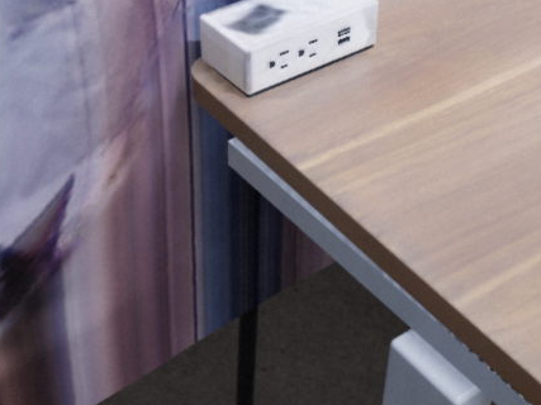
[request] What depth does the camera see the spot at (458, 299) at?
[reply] 65.0 centimeters.
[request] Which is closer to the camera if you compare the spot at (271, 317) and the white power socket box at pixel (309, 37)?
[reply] The white power socket box at pixel (309, 37).
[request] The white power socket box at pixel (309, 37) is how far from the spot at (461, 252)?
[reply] 23.9 centimeters.
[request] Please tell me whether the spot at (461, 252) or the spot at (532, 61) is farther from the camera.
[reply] The spot at (532, 61).
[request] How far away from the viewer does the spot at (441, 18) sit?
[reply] 91.5 centimeters.
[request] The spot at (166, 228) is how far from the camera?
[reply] 97.1 centimeters.
